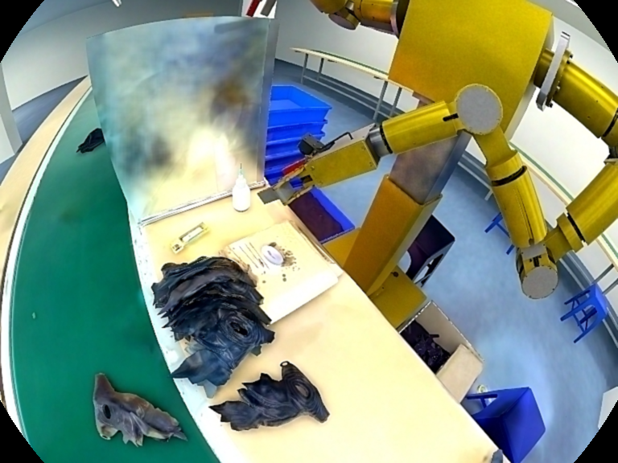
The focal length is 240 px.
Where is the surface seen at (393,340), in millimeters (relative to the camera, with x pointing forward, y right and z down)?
(386, 152, 195)

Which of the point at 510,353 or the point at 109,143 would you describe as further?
the point at 510,353

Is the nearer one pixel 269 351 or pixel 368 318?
pixel 269 351

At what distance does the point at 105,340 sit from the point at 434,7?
2.895 ft

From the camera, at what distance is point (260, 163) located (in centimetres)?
55.6

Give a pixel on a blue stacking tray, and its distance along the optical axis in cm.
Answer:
[279, 129], 114.0 cm

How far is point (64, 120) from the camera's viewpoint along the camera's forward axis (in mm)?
813

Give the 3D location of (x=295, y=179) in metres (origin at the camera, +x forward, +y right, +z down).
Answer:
(1.535, -0.085, -0.334)

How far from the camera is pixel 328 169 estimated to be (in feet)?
1.027

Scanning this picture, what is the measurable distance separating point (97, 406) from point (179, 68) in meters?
0.552

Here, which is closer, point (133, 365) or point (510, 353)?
point (133, 365)

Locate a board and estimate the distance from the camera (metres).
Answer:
[279,281], 0.413 metres

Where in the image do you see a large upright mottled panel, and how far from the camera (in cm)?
(166, 128), 35.7 cm

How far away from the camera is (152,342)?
1.016 ft

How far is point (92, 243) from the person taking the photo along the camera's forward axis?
39.9 centimetres

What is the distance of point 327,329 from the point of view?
386mm

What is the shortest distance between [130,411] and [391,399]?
39.6 centimetres

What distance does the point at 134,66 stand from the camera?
24.2 cm

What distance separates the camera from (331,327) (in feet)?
1.276

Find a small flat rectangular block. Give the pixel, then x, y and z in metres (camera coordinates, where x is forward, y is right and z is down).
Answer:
[198, 231], at (0.464, -0.228, -0.001)

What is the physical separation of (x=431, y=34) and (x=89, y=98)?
7.006 ft
